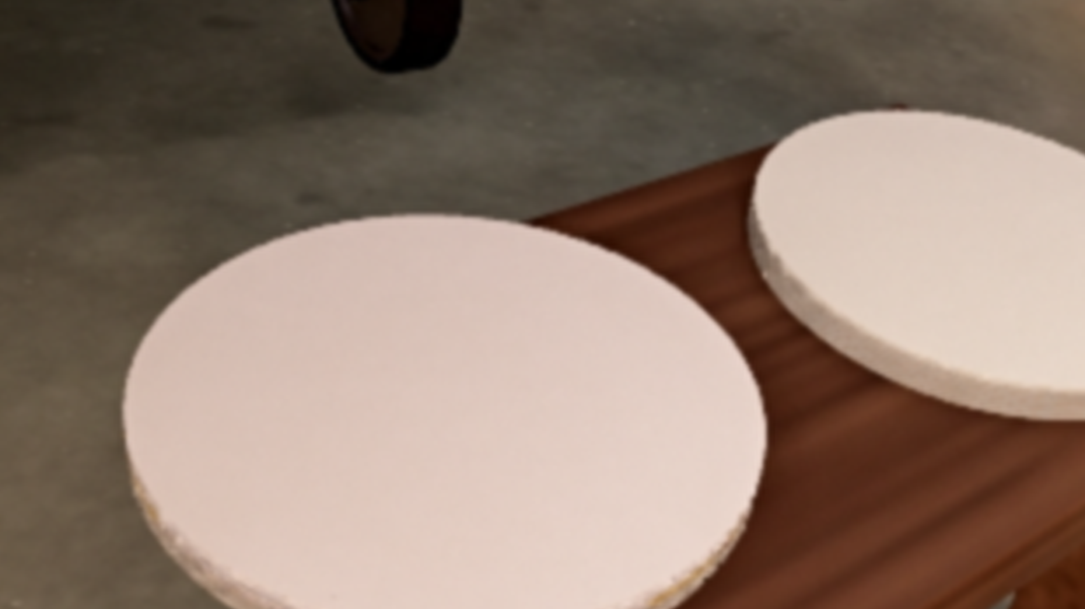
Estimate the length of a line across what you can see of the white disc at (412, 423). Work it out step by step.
True span ≈ 20.1 cm
Edges: (126, 423), (766, 423)
Span in the image = 766 - 126 = 640 px
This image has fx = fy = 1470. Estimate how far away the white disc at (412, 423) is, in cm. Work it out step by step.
Distance from the camera = focal length × true span / span in the image = 1470 × 20.1 / 640 = 46.2 cm
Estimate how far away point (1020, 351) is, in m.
0.56
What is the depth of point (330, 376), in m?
0.48
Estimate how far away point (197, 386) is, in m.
0.46
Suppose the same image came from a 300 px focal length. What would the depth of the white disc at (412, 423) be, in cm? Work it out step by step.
Distance from the camera = focal length × true span / span in the image = 300 × 20.1 / 640 = 9.4 cm
